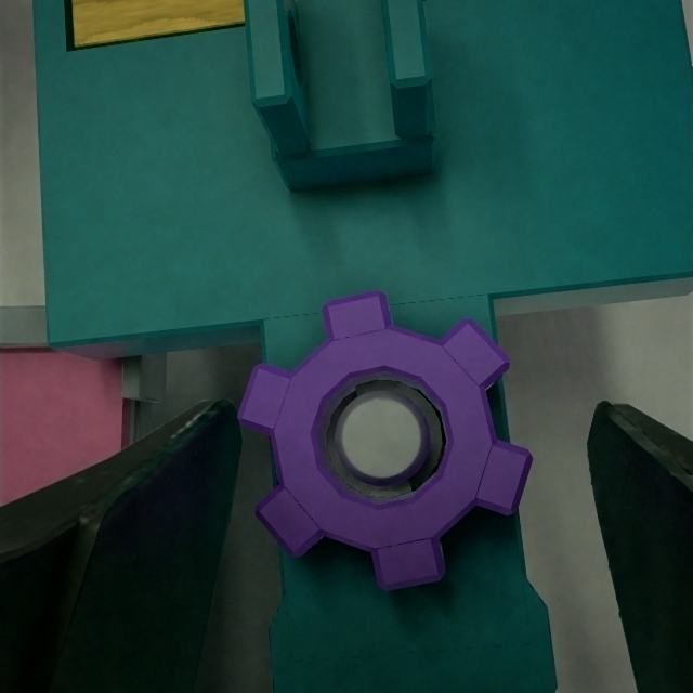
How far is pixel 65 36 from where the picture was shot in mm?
172

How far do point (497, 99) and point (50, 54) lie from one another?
0.310 feet

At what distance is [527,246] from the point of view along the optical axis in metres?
0.16

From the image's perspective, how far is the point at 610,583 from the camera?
0.28 metres

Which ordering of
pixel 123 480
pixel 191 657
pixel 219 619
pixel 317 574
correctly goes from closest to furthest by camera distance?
pixel 123 480
pixel 191 657
pixel 317 574
pixel 219 619

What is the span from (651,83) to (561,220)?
0.03 meters

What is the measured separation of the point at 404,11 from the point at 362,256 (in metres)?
0.05

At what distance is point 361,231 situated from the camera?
0.16 m

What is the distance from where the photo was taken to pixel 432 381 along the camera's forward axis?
13.1 centimetres

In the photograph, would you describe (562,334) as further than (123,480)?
Yes

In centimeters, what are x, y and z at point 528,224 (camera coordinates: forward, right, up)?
(15.7, 3.5, 2.4)

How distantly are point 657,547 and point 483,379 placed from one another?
36 millimetres

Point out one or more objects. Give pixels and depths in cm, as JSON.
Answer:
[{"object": "star knob", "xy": [453, 391], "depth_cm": 13.0}]

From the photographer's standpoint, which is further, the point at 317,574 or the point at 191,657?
the point at 317,574

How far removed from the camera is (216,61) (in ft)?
0.55

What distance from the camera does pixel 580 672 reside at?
0.903 ft

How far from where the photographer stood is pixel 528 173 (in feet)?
0.52

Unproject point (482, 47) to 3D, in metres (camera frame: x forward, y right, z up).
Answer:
(0.163, 0.027, 0.060)
